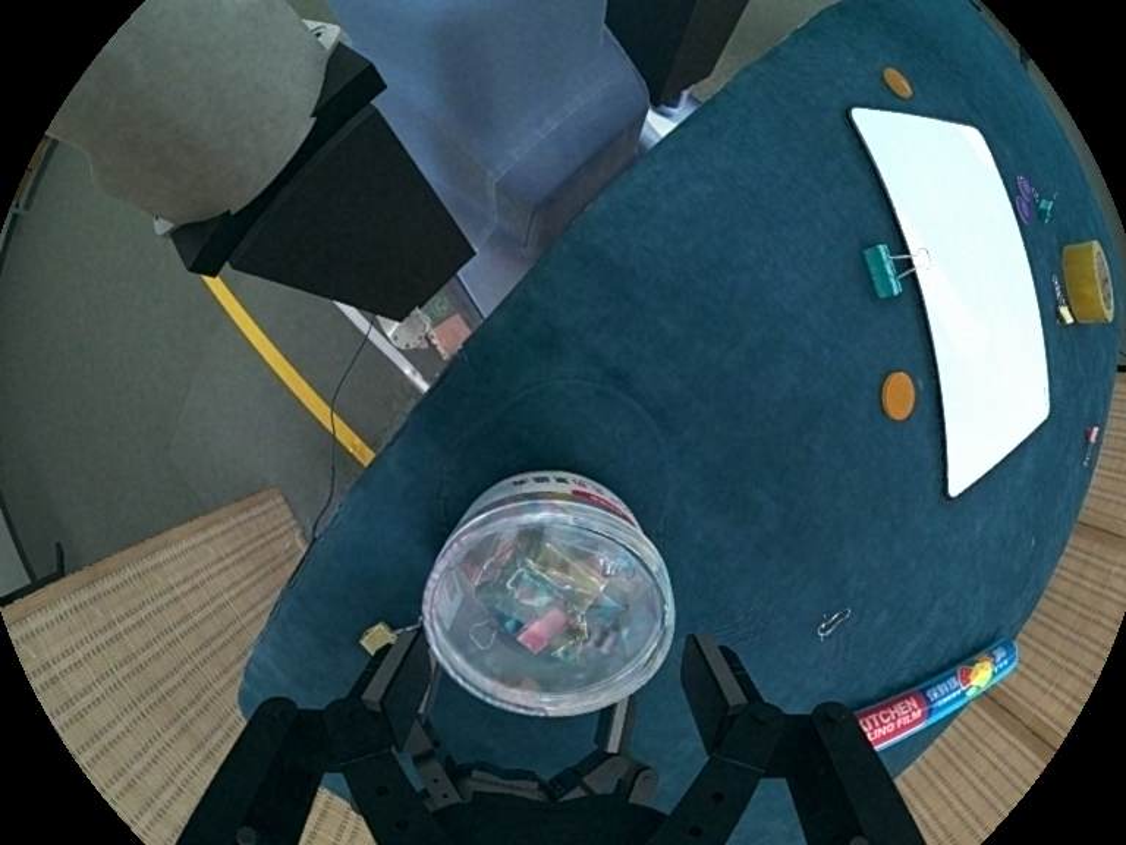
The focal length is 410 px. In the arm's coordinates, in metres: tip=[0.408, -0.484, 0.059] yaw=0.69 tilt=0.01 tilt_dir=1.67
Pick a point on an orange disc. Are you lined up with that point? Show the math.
Orange disc: pixel (899, 385)
Where the gripper would land: (555, 616)
Offset right in the image ≈ 0.216 m
Offset up in the image ≈ 0.092 m
Image right, in the arm's axes = (cos(yaw), sin(yaw)) = (cos(0.69), sin(0.69)) = (0.771, 0.637)
Image up, in the arm's axes = (-sin(yaw), cos(yaw)) = (-0.637, 0.771)
Move = offset right · image right + offset up · image up = 0.216 · (0.771, 0.637) + 0.092 · (-0.637, 0.771) = (0.108, 0.209) m
Goal = tip + move = (0.408, -0.484) + (0.108, 0.209) = (0.516, -0.275) m
Length of the move = √(0.108² + 0.209²) = 0.235 m
Lined up (within 0.02 m)? 0.235 ≥ 0.02, so no
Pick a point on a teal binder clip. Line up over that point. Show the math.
Teal binder clip: pixel (878, 254)
Where the gripper would land: (555, 616)
Offset right in the image ≈ 0.196 m
Offset up in the image ≈ 0.171 m
Image right, in the arm's axes = (cos(yaw), sin(yaw)) = (cos(0.69), sin(0.69)) = (0.771, 0.637)
Image up, in the arm's axes = (-sin(yaw), cos(yaw)) = (-0.637, 0.771)
Move = offset right · image right + offset up · image up = 0.196 · (0.771, 0.637) + 0.171 · (-0.637, 0.771) = (0.042, 0.257) m
Goal = tip + move = (0.408, -0.484) + (0.042, 0.257) = (0.450, -0.227) m
Length of the move = √(0.042² + 0.257²) = 0.260 m
Lined up before the move (within 0.02 m)? 0.260 ≥ 0.02, so no
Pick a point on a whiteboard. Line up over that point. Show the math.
Whiteboard: pixel (1000, 304)
Where the gripper would land: (555, 616)
Offset right in the image ≈ 0.373 m
Offset up in the image ≈ 0.168 m
Image right, in the arm's axes = (cos(yaw), sin(yaw)) = (cos(0.69), sin(0.69)) = (0.771, 0.637)
Image up, in the arm's axes = (-sin(yaw), cos(yaw)) = (-0.637, 0.771)
Move = offset right · image right + offset up · image up = 0.373 · (0.771, 0.637) + 0.168 · (-0.637, 0.771) = (0.181, 0.367) m
Goal = tip + move = (0.408, -0.484) + (0.181, 0.367) = (0.589, -0.117) m
Length of the move = √(0.181² + 0.367²) = 0.409 m
Lined up before the move (within 0.02 m)? 0.409 ≥ 0.02, so no
